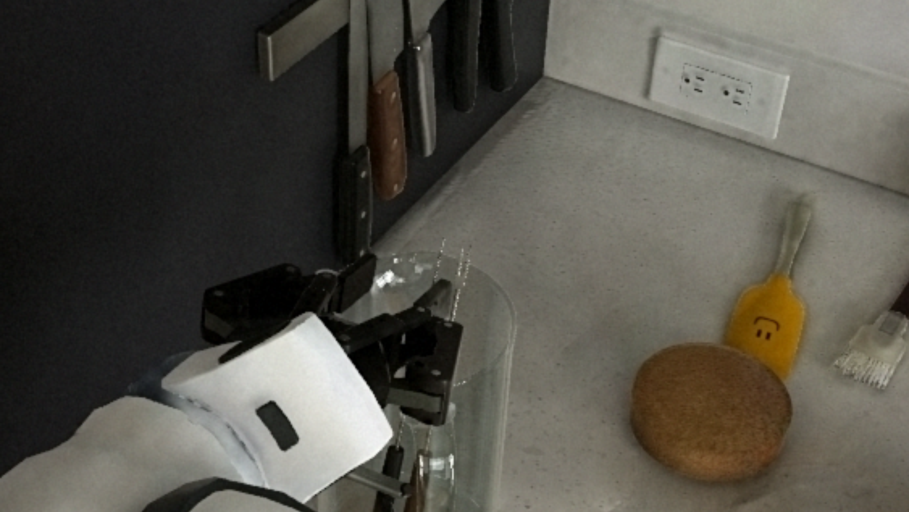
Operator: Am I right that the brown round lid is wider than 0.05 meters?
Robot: yes
